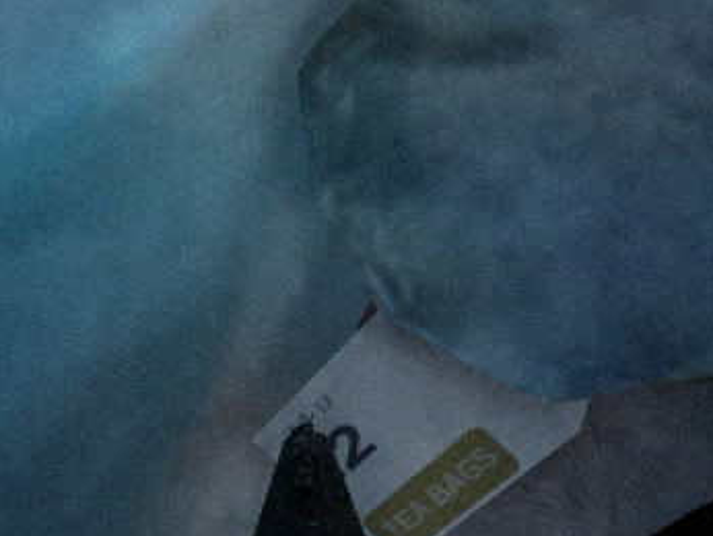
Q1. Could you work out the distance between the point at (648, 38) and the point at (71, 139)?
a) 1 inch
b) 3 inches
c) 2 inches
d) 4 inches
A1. b

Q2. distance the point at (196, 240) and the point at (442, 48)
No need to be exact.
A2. 2 inches

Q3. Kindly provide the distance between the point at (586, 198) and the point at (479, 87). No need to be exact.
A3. 1 inch

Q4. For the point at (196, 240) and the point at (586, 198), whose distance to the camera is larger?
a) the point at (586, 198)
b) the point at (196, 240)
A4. b

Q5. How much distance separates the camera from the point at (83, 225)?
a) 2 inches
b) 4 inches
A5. b

